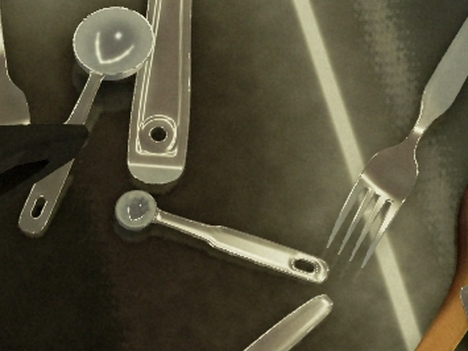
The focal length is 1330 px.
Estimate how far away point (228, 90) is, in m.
0.705
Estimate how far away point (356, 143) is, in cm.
69.6
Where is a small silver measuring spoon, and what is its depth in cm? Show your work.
Location: (256, 250)
Edges: (116, 204), (329, 266)
Apparent span = √((329 - 116)² + (266 - 204)²) = 222 px
Actual span ≈ 11.2 cm
Distance from the camera = focal length × actual span / apparent span = 1330 × 11.2 / 222 = 67.1 cm
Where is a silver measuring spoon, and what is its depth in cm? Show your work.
Location: (106, 40)
Edges: (72, 38), (113, 80)
Apparent span = √((113 - 72)² + (80 - 38)²) = 59 px
Actual span ≈ 3.2 cm
Distance from the camera = focal length × actual span / apparent span = 1330 × 3.2 / 59 = 72.1 cm
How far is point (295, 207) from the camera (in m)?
0.681
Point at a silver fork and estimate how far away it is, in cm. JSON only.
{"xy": [396, 181], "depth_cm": 68.4}
